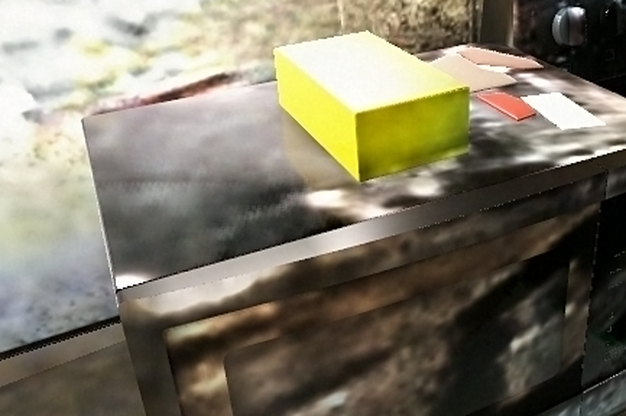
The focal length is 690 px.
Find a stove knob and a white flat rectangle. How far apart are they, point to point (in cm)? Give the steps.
Stove knob: at (570, 20), depth: about 81.9 cm
White flat rectangle: at (554, 107), depth: about 59.0 cm
Gap across the image: about 14.1 cm
Depth gap = 81.9 - 59.0 = 22.9 cm
Total distance = sqrt(gap across the image^2 + depth gap^2) = sqrt(14.1^2 + 22.9^2) = 26.9 cm
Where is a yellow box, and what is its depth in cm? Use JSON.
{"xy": [376, 119], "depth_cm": 47.3}
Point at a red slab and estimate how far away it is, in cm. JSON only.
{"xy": [509, 106], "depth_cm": 59.3}
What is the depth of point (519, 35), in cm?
81.3
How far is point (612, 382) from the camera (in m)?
0.600
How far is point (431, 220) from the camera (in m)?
0.440
